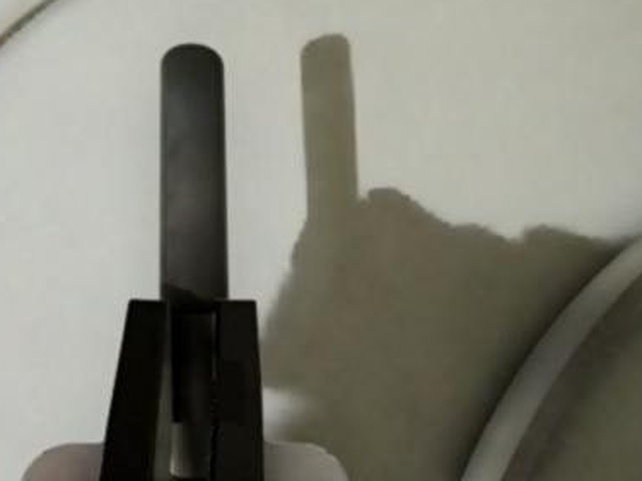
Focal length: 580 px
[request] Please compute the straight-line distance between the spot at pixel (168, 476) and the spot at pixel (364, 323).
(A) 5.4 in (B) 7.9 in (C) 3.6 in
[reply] C
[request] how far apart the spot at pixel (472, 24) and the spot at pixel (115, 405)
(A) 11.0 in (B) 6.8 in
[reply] B
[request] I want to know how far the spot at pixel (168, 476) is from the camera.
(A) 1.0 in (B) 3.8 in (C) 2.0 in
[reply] B
